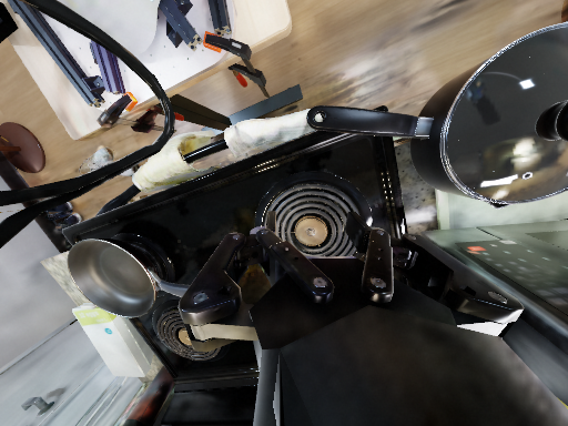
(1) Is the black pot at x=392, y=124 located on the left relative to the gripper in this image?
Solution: No
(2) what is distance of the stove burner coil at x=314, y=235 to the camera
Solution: ~34.6 centimeters
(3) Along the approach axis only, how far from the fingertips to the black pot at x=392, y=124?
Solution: ~12.5 centimeters
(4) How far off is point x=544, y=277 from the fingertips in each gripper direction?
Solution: Right by 30.4 centimeters / down by 8.9 centimeters / forward by 0.6 centimeters
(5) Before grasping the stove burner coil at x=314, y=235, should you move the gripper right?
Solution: Yes
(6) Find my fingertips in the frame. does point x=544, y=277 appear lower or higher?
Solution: Lower
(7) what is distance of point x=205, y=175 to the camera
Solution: ~33.8 centimeters
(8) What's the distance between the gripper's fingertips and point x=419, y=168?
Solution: ~26.6 centimeters
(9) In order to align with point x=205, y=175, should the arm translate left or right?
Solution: Left
